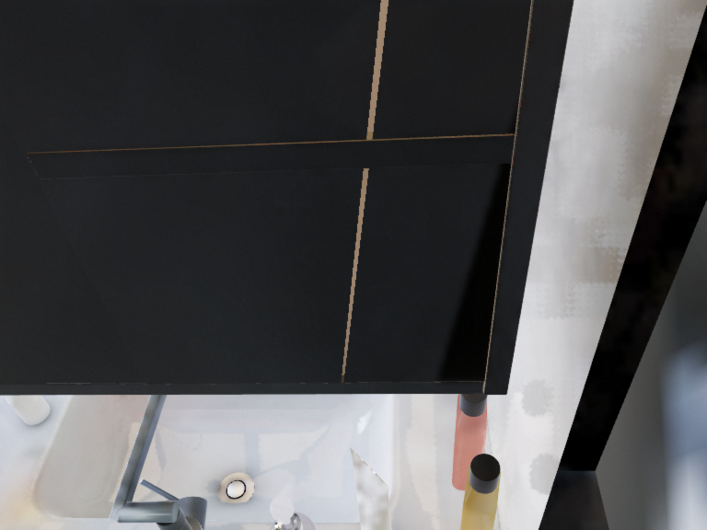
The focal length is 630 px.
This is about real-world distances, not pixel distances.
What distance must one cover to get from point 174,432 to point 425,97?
0.991 meters

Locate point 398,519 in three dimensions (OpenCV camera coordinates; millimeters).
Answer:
(61, 349, 858)

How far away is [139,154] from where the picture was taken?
29.7 centimetres

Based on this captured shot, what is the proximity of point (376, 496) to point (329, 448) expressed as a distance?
372mm

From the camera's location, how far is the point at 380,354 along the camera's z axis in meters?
0.402

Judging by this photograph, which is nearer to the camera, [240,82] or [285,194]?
[240,82]

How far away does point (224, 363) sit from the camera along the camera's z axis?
416 millimetres

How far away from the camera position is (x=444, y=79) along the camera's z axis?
26.4 centimetres

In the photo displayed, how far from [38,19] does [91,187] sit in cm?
8.5

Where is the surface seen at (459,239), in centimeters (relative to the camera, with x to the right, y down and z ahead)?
(5.6, -1.3, 32.8)

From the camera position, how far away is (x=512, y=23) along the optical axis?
246 millimetres

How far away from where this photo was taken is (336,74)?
26.4 cm

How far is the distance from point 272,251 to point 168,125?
88 mm

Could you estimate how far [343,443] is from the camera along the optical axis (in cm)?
107.5

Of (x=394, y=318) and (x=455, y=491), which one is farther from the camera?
(x=455, y=491)

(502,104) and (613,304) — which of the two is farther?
(613,304)

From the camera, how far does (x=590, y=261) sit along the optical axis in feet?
1.296
